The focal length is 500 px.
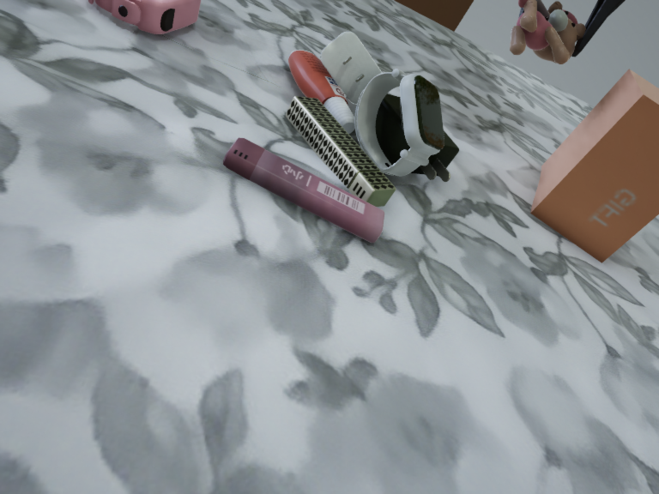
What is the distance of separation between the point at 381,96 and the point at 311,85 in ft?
0.146

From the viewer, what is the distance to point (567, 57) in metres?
0.359

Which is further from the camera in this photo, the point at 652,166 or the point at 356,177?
the point at 652,166

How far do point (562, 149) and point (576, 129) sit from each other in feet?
0.069

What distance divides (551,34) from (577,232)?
0.144 m

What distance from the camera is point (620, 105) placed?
1.080 feet

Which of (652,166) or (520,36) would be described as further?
(520,36)

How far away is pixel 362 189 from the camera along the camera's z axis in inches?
9.92

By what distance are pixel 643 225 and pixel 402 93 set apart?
0.640 ft

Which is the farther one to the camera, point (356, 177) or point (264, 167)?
point (356, 177)

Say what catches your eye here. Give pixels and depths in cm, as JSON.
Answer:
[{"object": "white smartwatch", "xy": [426, 114], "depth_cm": 26.8}, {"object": "toy figurine", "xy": [549, 41], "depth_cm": 36.1}, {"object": "patterned rectangular block", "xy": [362, 181], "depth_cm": 25.1}, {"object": "pink rectangular bar", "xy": [323, 199], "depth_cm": 22.7}, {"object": "orange carton", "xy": [574, 195], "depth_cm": 34.1}]

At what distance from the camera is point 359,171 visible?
0.832 ft

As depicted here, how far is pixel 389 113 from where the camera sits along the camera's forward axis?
0.996ft

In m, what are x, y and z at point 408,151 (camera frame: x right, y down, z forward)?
(0.043, -0.052, 0.270)

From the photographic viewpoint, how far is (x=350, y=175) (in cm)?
25.7

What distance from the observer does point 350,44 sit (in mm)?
304

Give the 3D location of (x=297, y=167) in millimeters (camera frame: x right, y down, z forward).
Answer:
(-15, -38, 235)

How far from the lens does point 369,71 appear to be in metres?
0.310
